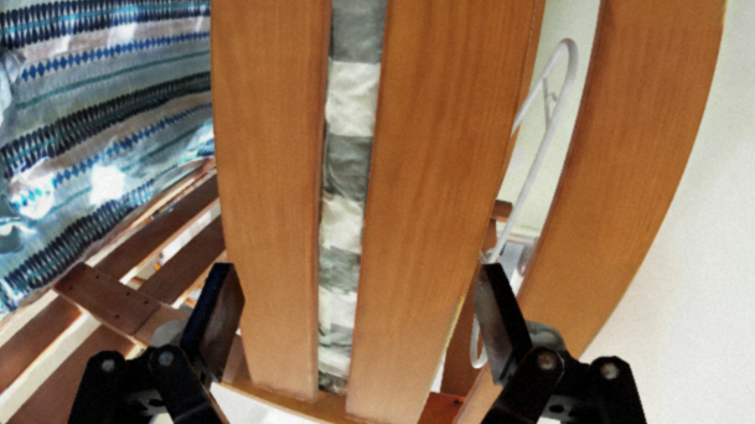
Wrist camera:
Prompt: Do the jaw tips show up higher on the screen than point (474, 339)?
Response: Yes.

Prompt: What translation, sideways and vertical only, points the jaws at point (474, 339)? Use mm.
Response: 115 millimetres right and 231 millimetres down, roughly.

